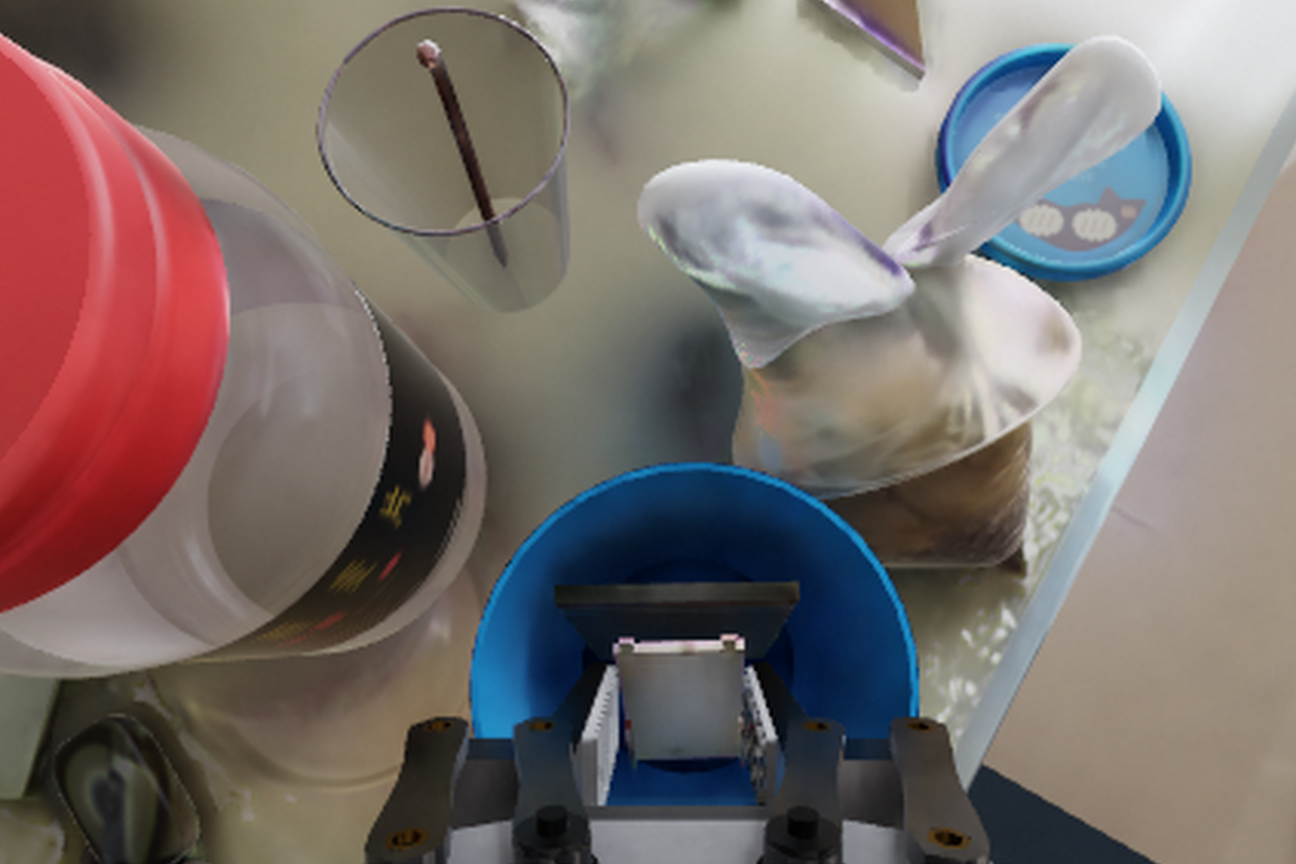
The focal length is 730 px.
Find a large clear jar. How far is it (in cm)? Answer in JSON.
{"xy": [314, 470], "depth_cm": 17.7}
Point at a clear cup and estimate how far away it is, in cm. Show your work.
Location: (409, 99)
Edge pixels: (398, 236), (549, 55)
Span in pixels = √((549 − 398)² + (236 − 55)²) = 236 px
Actual span ≈ 8.5 cm
Depth = focal length × actual span / span in pixels = 730 × 8.5 / 236 = 26.3 cm
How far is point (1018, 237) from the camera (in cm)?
33.5
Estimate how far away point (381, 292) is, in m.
0.340
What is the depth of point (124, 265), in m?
0.131
